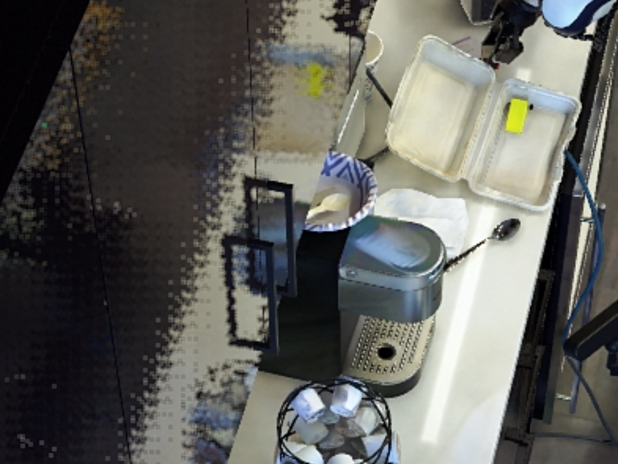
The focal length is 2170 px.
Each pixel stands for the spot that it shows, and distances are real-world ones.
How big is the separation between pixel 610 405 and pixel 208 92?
7.983 ft

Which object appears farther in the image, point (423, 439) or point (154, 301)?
point (423, 439)

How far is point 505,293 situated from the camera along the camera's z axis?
139.57 inches

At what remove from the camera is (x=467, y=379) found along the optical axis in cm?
343.9

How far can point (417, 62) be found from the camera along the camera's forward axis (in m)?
3.71

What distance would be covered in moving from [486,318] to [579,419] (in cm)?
98.0

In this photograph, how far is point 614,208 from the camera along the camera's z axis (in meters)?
4.77

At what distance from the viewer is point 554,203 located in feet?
12.14

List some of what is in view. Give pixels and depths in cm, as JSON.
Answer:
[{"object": "white foam clamshell container", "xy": [452, 104], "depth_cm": 373.7}, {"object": "yellow block", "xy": [516, 110], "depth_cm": 373.7}, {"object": "cable", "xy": [552, 434], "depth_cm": 439.4}]

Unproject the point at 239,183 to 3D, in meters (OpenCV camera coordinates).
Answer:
(-0.077, -0.054, 2.414)

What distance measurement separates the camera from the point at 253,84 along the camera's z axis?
7.841ft

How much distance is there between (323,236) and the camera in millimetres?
3204

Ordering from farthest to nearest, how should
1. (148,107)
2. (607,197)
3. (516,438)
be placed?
(607,197) → (516,438) → (148,107)

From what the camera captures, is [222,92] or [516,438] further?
[516,438]

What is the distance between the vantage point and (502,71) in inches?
151.66

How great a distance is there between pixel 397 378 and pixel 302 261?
0.31 meters

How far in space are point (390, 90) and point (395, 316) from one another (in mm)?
711

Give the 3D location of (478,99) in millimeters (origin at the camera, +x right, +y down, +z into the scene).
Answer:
(293, -228, 3741)
